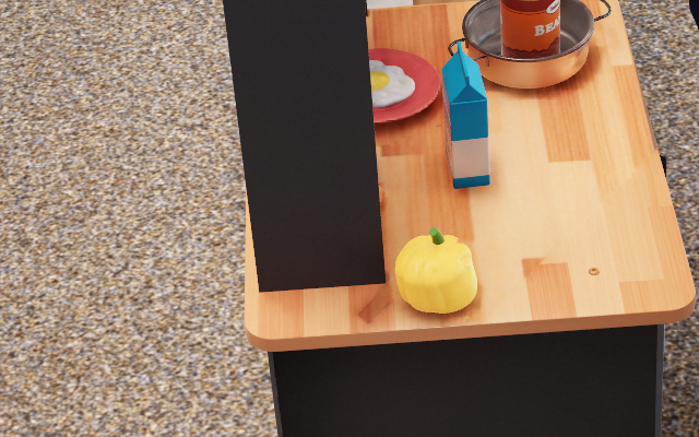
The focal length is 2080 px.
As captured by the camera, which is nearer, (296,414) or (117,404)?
(296,414)

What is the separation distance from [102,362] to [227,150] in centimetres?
37.2

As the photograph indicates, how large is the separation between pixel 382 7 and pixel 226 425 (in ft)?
1.863

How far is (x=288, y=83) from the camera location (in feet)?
4.165

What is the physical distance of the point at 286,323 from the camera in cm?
134.7

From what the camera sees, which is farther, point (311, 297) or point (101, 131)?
point (101, 131)

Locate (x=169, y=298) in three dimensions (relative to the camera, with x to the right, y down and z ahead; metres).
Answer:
(-0.190, 0.085, 2.199)

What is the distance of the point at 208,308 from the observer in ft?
7.159

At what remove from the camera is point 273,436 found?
6.643ft

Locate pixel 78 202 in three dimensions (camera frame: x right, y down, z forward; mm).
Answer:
(-306, -18, 2342)

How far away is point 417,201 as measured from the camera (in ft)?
4.718

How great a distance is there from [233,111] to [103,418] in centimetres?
52.6

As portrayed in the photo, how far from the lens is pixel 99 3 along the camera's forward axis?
2.670 m

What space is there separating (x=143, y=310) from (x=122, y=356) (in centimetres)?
7.2

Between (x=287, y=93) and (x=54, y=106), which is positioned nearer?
(x=287, y=93)

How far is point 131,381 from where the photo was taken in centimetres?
210.1

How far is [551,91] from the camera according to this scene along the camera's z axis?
1.531m
